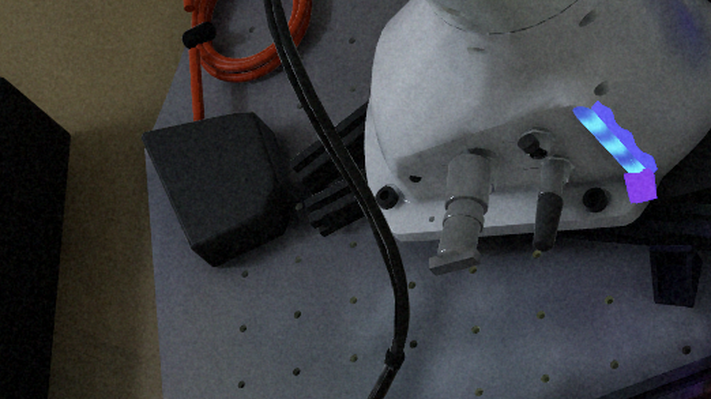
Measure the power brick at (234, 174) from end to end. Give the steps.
Physical size ≈ 8.2 cm
Opposite edges: (170, 204), (281, 154)
Size in the image = √((281 − 170)² + (204 − 154)²) = 122 px
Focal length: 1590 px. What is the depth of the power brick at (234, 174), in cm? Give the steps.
Depth = focal length × physical size ÷ size in the image = 1590 × 8.2 ÷ 122 = 106.9 cm
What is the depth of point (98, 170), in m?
1.177
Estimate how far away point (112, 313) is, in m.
1.108
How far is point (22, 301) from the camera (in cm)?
110.3
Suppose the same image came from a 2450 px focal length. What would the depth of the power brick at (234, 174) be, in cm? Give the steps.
Depth = focal length × physical size ÷ size in the image = 2450 × 8.2 ÷ 122 = 164.7 cm
